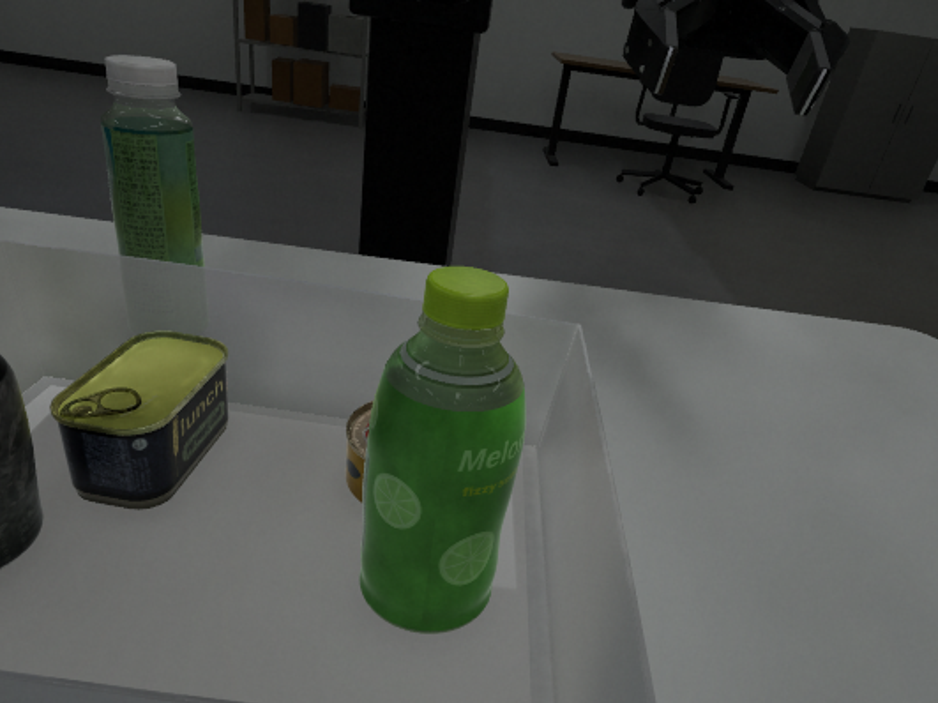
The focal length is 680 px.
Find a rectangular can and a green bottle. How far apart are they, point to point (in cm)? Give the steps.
Rectangular can: pixel (172, 389), depth ≈ 35.2 cm
Green bottle: pixel (435, 582), depth ≈ 27.8 cm
Difference in the image plane ≈ 16.0 cm
Depth difference = 35.2 − 27.8 = 7.4 cm
Distance = √(difference in the image plane² + depth difference²) = √(16.0² + 7.4²) = 17.6 cm
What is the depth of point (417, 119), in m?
1.026
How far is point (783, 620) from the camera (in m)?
0.338
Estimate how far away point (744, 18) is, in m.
0.410
